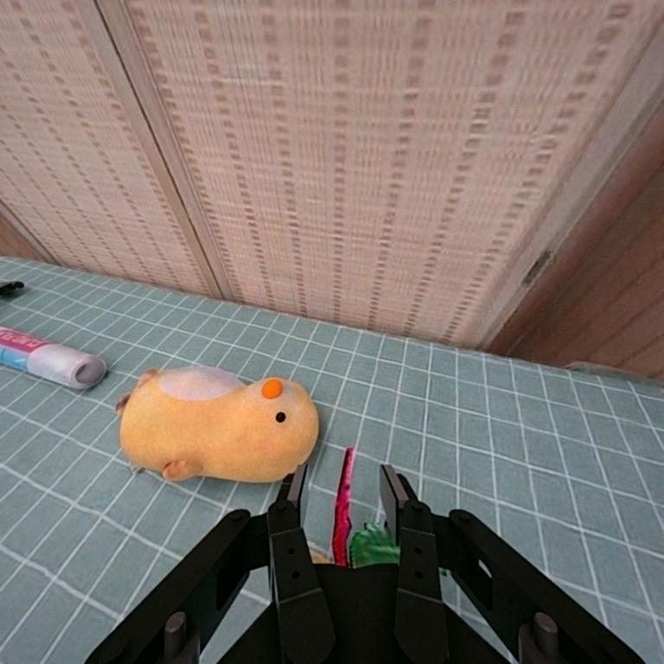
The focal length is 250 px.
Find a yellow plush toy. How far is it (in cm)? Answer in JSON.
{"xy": [272, 435], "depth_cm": 22.5}
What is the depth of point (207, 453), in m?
0.225
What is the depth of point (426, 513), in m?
0.109
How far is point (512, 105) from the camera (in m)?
0.207
